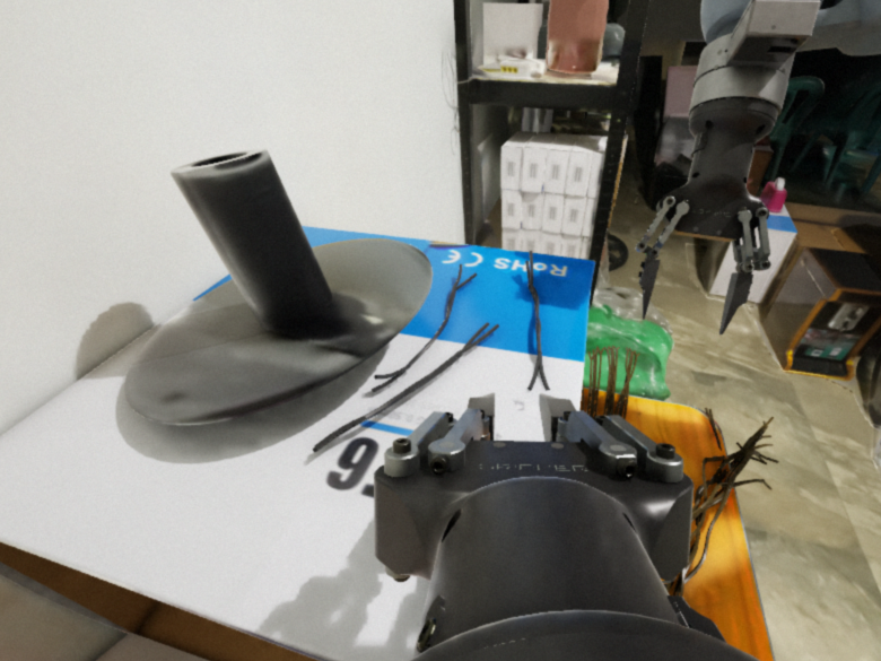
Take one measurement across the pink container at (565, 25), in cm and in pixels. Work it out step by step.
Real size ≈ 12.9 cm
Edge pixels: (547, 24), (604, 31)
Apparent size = √((604 − 547)² + (31 − 24)²) = 57 px
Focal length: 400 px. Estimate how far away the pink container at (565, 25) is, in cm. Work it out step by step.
Depth = focal length × real size ÷ apparent size = 400 × 12.9 ÷ 57 = 90.5 cm
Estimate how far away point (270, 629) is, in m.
0.18
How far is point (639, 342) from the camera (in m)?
1.06
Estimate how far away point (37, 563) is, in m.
0.29
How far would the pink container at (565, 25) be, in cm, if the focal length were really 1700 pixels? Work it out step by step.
Depth = focal length × real size ÷ apparent size = 1700 × 12.9 ÷ 57 = 384.7 cm
